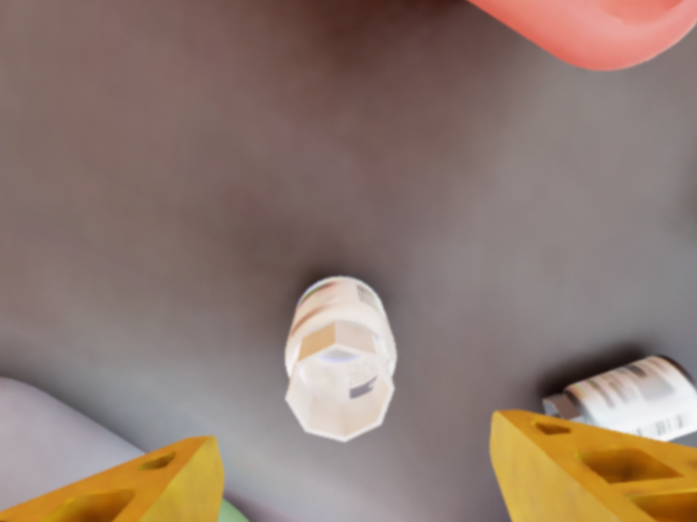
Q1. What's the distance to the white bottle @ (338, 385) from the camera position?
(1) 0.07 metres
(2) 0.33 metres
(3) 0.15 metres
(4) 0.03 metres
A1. 3

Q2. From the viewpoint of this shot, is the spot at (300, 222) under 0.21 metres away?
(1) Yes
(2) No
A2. 1

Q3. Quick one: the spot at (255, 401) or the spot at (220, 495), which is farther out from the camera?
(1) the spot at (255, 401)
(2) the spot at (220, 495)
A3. 1

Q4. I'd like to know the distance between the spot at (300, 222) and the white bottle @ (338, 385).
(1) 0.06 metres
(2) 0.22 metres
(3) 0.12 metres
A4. 1

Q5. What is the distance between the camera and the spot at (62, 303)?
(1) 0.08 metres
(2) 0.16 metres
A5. 2

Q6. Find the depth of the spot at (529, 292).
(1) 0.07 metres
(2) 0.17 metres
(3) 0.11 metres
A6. 2

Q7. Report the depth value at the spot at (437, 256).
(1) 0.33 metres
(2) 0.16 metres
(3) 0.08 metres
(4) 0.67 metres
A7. 2

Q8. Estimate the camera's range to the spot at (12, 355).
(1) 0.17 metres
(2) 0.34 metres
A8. 1

